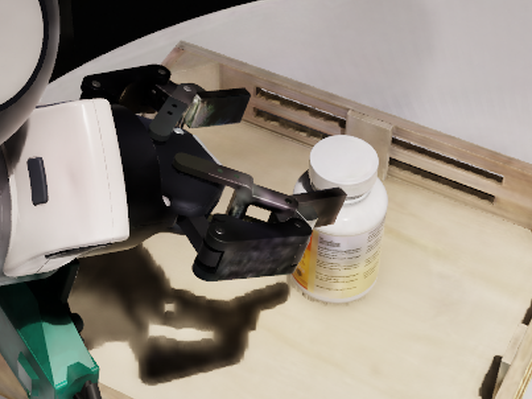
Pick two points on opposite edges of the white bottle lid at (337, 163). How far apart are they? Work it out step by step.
Physical size ≈ 3.9 cm
Edge pixels: (310, 158), (377, 171)
Apparent size = sqrt((377 - 310)^2 + (171 - 158)^2) = 68 px
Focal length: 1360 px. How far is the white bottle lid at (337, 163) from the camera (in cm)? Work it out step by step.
Distance from the camera = focal length * physical size / apparent size = 1360 * 3.9 / 68 = 78.0 cm
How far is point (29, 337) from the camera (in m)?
0.672
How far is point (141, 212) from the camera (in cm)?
66.5
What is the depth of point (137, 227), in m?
0.669
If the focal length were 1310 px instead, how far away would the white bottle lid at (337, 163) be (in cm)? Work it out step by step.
Distance from the camera = focal length * physical size / apparent size = 1310 * 3.9 / 68 = 75.1 cm
